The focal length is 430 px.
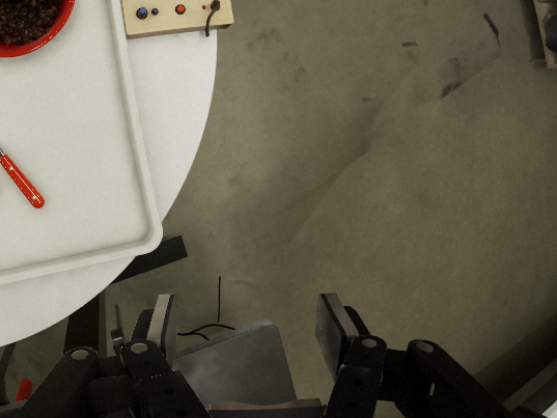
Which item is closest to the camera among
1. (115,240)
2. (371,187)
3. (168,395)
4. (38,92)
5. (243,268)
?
(168,395)

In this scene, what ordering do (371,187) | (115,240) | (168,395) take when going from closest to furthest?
(168,395) → (115,240) → (371,187)

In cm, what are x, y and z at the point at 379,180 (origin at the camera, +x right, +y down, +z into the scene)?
(38.1, -10.4, 160.5)

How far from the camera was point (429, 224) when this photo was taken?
1.741 m

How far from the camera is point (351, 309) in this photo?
0.171 meters

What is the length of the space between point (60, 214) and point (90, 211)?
0.042m

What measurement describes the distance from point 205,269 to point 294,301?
0.357 m

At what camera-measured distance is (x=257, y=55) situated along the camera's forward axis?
1354mm

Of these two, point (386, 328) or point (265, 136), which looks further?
point (386, 328)

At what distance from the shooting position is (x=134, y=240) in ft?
1.868

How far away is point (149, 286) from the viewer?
1328 millimetres

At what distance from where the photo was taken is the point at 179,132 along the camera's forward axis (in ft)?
1.901

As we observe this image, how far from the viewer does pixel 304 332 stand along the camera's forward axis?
157.9cm

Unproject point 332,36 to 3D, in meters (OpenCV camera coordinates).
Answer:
(0.203, -0.607, 1.449)

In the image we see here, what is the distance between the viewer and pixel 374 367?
123mm

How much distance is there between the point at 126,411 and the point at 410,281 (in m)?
1.464

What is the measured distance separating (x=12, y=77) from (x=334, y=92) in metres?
1.169

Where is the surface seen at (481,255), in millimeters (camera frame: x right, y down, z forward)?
(975, 220, 1909)

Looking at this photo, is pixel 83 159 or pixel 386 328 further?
pixel 386 328

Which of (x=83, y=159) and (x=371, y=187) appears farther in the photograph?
(x=371, y=187)

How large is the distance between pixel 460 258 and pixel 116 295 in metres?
1.453

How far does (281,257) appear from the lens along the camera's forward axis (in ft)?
4.898

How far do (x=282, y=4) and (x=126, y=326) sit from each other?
1200 millimetres
